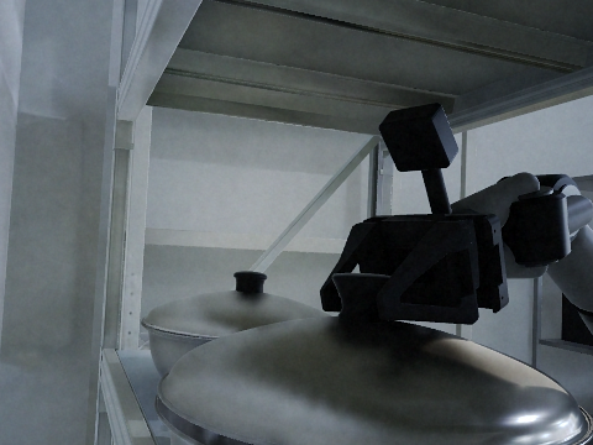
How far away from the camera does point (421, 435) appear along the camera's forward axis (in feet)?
0.735

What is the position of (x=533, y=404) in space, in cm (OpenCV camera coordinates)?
(10.8, 8.3, 25.6)

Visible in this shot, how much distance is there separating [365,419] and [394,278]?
0.111 meters

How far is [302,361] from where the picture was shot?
0.269 meters

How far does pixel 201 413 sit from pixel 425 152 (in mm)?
228

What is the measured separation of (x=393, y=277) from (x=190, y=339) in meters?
0.282

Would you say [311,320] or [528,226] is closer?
[311,320]

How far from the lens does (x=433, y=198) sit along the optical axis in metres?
0.402

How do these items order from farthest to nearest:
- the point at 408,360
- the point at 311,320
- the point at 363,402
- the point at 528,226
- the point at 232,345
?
1. the point at 528,226
2. the point at 311,320
3. the point at 232,345
4. the point at 408,360
5. the point at 363,402

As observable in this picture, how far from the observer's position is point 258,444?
0.228 m

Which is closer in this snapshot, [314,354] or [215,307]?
[314,354]

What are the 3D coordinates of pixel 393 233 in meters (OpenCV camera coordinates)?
(0.068, 0.007, 0.389)

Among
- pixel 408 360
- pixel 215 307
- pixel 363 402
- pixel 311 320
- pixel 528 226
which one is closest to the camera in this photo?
pixel 363 402

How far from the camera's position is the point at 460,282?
0.356 m

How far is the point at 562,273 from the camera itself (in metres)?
0.528

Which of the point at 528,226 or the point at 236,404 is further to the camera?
the point at 528,226

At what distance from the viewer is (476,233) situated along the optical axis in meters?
0.370

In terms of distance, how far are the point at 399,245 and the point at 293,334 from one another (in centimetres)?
11.9

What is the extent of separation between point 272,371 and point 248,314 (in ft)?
0.992

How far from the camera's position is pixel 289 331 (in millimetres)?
313

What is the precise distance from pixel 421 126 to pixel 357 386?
0.190m

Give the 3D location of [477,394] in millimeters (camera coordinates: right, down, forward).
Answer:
(81, 78, 250)

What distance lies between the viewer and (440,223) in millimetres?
356
